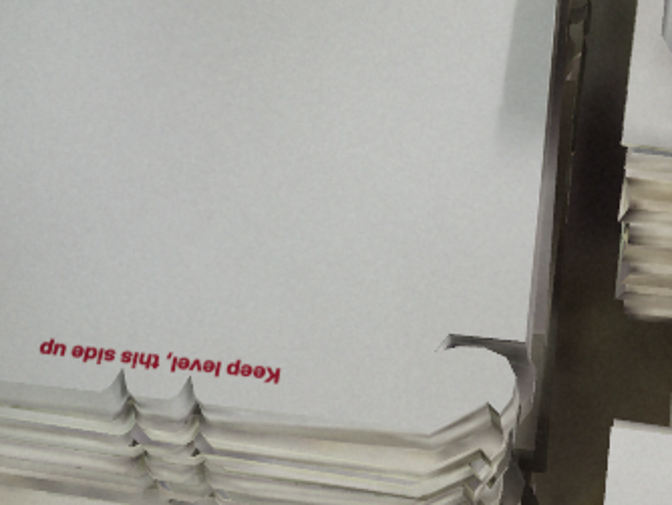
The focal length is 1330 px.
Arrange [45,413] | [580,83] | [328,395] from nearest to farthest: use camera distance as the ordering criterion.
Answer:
[328,395] < [45,413] < [580,83]

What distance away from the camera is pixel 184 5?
719mm

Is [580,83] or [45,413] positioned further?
[580,83]

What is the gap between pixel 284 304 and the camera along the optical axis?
0.643 m

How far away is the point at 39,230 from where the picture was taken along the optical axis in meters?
0.668

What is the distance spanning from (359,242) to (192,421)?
121 mm

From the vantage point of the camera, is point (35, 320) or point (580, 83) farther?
point (580, 83)

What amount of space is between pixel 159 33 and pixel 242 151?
0.087 m

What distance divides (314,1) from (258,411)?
0.752 ft

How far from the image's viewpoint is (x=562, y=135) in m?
0.819

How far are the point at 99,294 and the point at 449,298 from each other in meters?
0.169

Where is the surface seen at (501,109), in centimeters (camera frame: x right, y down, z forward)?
(8.5, -7.4, 67.7)

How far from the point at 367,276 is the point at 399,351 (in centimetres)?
4.1

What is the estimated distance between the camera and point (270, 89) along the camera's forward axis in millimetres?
692

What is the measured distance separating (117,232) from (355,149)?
125mm

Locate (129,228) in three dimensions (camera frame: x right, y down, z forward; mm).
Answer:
(-102, -12, 665)

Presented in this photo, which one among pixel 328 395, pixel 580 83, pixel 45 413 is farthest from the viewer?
pixel 580 83

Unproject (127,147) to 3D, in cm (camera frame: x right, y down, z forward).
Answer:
(-10.6, -5.4, 68.4)

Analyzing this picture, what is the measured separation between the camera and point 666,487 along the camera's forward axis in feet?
2.332

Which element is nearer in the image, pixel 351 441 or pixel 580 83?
pixel 351 441

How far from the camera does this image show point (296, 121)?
68.3 cm

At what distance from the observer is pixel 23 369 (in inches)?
25.10

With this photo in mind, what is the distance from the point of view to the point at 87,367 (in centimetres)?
63.6
